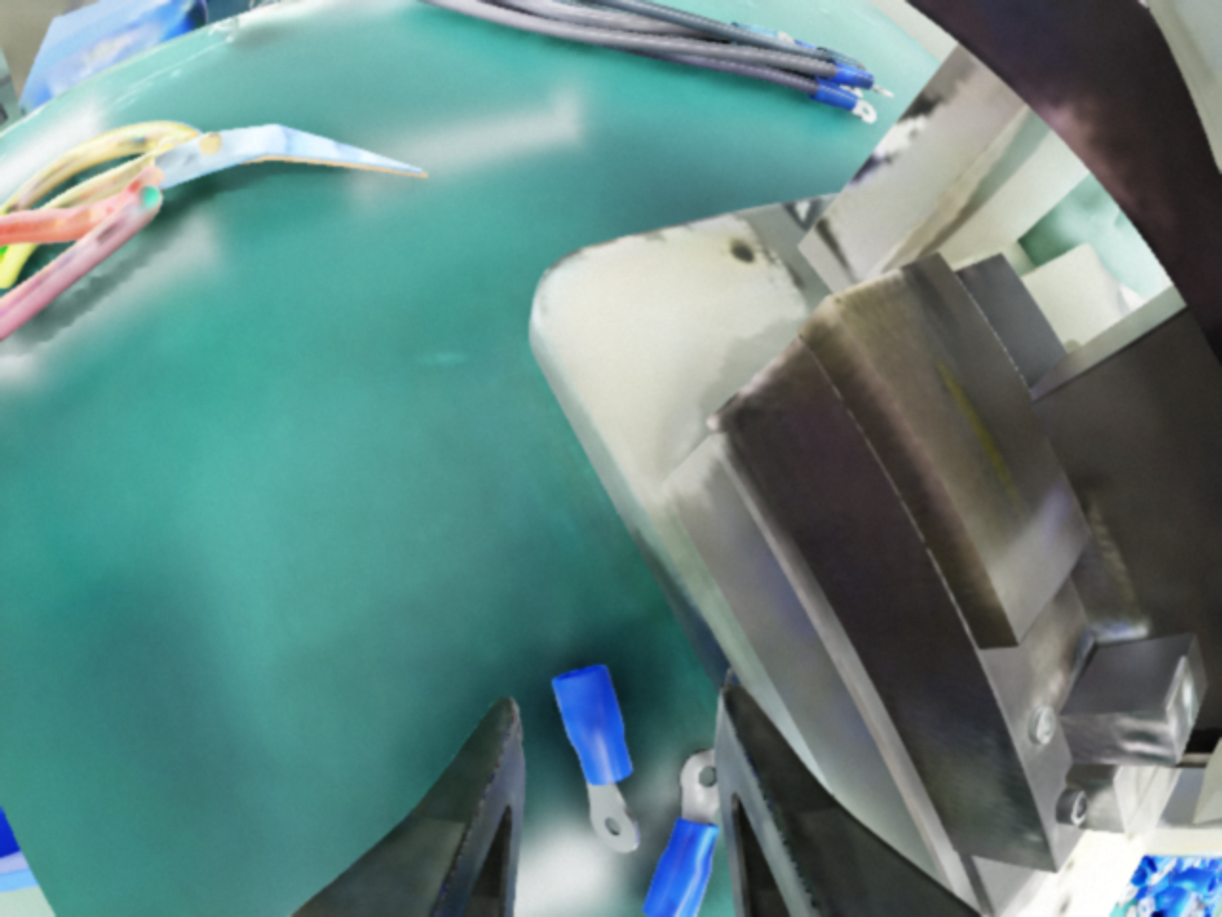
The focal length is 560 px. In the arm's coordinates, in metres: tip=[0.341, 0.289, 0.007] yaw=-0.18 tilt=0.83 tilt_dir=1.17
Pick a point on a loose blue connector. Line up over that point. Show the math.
Loose blue connector: pixel (579, 696)
Where the gripper would land: (604, 707)
Gap right in the picture: about -0.006 m
Gap up in the picture: about 0.003 m
Picture right, in the arm's axes = (cos(yaw), sin(yaw)) = (cos(-0.18), sin(-0.18)) = (0.984, -0.179)
Picture up, in the arm's axes = (-sin(yaw), cos(yaw)) = (0.179, 0.984)
Move = gap right * picture right + gap up * picture up = -0.006 * (0.984, -0.179) + 0.003 * (0.179, 0.984) = (-0.005, 0.004) m
New position = tip + move = (0.341, 0.289) + (-0.005, 0.004) = (0.336, 0.293) m
Length of the move = sqrt((-0.005)^2 + 0.004^2) = 0.006 m
Lined up before the move (within 0.02 m)? 0.006 < 0.02, so yes
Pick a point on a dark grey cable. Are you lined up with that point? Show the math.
Dark grey cable: pixel (640, 23)
Where the gripper would land: (604, 707)
Gap right in the picture: about 0.016 m
Gap up in the picture: about 0.253 m
Picture right, in the arm's axes = (cos(yaw), sin(yaw)) = (cos(-0.18), sin(-0.18)) = (0.984, -0.179)
Picture up, in the arm's axes = (-sin(yaw), cos(yaw)) = (0.179, 0.984)
Move = gap right * picture right + gap up * picture up = 0.016 * (0.984, -0.179) + 0.253 * (0.179, 0.984) = (0.061, 0.246) m
New position = tip + move = (0.341, 0.289) + (0.061, 0.246) = (0.402, 0.535) m
Length of the move = sqrt(0.061^2 + 0.246^2) = 0.253 m
Lined up (within 0.02 m)? 0.253 >= 0.02, so no
